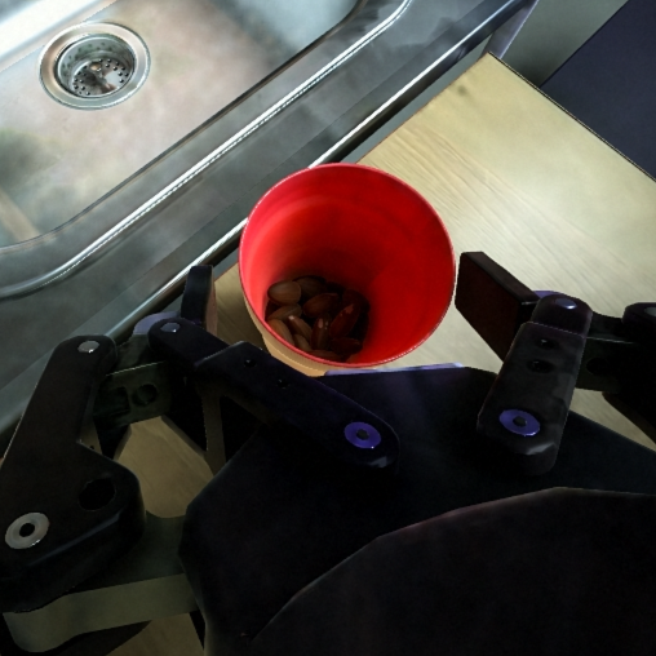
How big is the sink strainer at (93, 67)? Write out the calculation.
Physical size ≈ 8.2 cm
Opposite edges: (56, 67), (133, 67)
Apparent size = 133 - 56 = 77 px
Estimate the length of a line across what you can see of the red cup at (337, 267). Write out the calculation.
Physical size ≈ 7.7 cm
Opposite edges: (240, 280), (453, 252)
Apparent size = sqrt((453 - 240)^2 + (280 - 252)^2) = 215 px
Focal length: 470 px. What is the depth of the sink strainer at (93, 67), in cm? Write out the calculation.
Depth = focal length * physical size / apparent size = 470 * 8.2 / 77 = 50.1 cm
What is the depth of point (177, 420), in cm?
11.7
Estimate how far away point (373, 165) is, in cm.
29.6
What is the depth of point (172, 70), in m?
0.509
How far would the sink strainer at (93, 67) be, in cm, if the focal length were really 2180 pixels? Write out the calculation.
Depth = focal length * physical size / apparent size = 2180 * 8.2 / 77 = 232.2 cm
